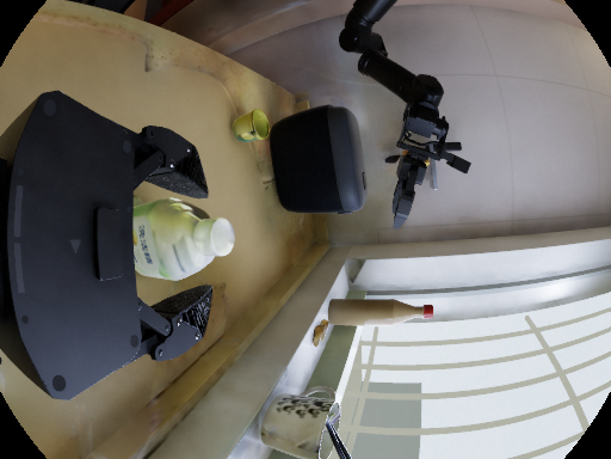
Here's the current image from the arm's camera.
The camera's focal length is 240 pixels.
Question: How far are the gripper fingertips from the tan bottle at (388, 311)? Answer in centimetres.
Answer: 42.1 centimeters.

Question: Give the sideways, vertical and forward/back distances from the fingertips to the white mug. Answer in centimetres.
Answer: 6.9 centimeters right, 23.0 centimeters down and 3.7 centimeters forward.

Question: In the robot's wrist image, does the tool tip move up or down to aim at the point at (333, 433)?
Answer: Down.

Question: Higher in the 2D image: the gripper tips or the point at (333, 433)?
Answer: The gripper tips.

